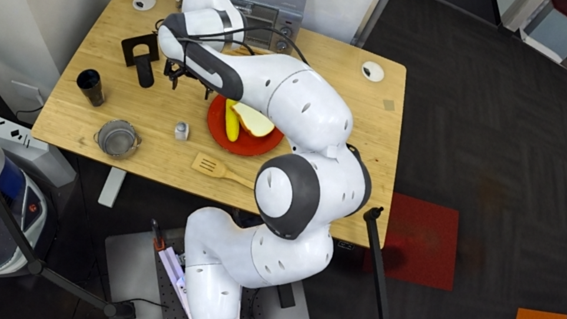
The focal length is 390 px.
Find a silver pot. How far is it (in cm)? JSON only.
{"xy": [112, 142], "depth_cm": 117.9}
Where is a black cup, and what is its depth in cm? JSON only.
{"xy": [95, 91], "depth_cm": 112.0}
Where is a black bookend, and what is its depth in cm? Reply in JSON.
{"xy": [142, 62], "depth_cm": 130.1}
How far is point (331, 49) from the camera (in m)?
1.437
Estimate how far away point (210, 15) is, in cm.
71.7
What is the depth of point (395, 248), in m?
2.043
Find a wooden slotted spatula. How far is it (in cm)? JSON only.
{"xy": [223, 169], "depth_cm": 119.0}
